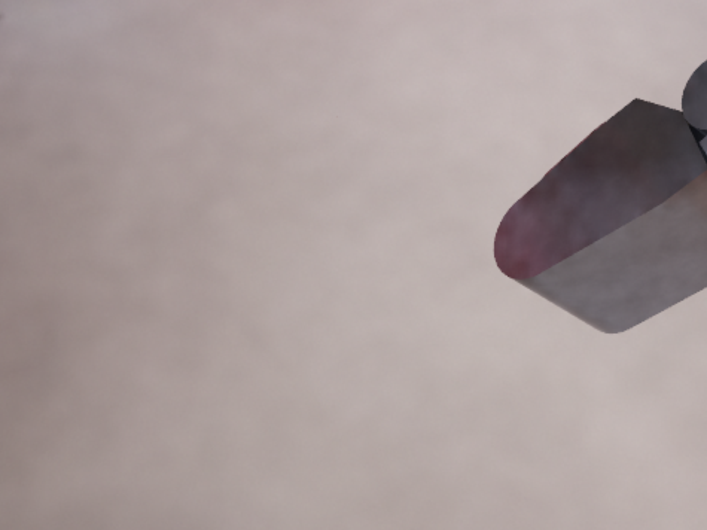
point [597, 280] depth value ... 0.420 m
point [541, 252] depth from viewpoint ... 0.418 m
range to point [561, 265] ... 0.414 m
